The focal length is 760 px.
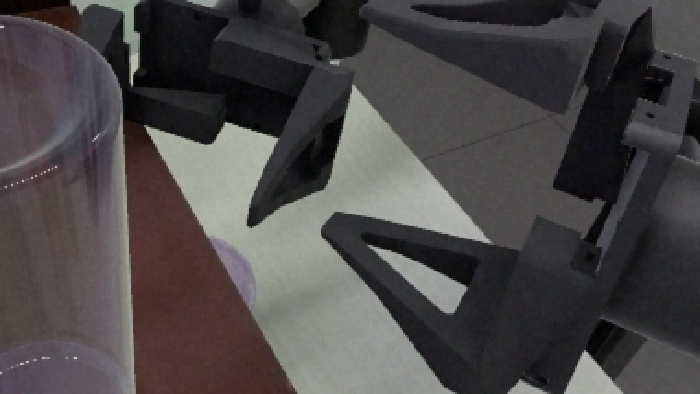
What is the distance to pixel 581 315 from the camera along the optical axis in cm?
23.1

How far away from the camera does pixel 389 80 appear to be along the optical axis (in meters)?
2.173

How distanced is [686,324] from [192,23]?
26.9 centimetres

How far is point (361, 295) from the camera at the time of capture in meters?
0.720

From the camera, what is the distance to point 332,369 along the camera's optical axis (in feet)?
2.171

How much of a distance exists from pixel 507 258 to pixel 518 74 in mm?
115

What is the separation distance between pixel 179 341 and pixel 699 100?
23.4 cm

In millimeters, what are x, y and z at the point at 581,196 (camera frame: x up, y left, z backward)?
(1, -79, -264)

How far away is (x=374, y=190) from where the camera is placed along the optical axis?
0.816 m

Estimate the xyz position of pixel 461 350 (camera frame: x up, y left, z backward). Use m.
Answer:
(-0.051, -0.037, -0.261)

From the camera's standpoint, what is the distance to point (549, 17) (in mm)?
242

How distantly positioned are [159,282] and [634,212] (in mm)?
225

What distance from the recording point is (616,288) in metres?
0.226

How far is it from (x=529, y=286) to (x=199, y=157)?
0.614 metres

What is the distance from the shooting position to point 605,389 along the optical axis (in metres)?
0.697

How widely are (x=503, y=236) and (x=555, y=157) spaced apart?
14.14 inches

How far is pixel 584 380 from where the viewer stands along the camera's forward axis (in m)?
0.700

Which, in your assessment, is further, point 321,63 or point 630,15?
point 321,63

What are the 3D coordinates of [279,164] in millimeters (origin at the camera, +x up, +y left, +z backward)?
(14, 31, -330)
